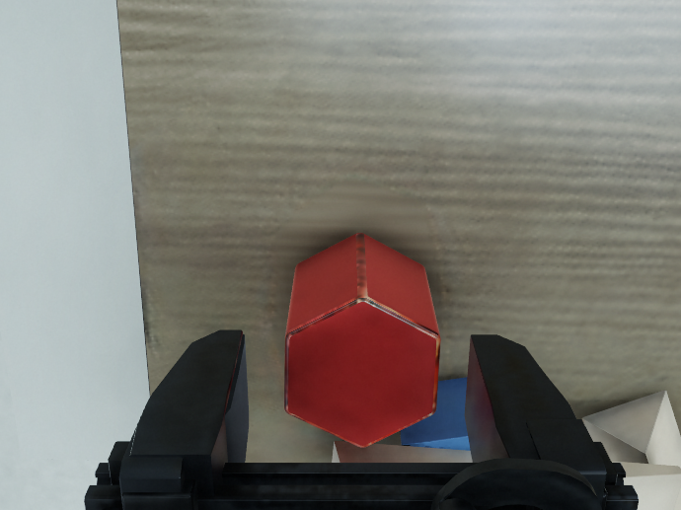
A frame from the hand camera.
What's the z-distance of point (x=142, y=291) from the camera? Report lengths in millimeters. Tell me briefly.
Answer:
I'd estimate 223 mm.
please estimate depth for point (x=328, y=280)
Report lengths in millimeters. Tell me briefly.
Answer:
That's 196 mm.
How far is point (x=328, y=280) located from point (x=211, y=165)? Report lengths in millimeters. Tell me briefly.
Answer:
45 mm
I need to know: is point (x=282, y=403) nearer the camera than point (x=486, y=15) is? Answer yes or no.
Answer:
no
From the camera, how far is point (x=211, y=165)? Report lengths in millimeters. Tell me briefly.
Answer:
Close to 208 mm.
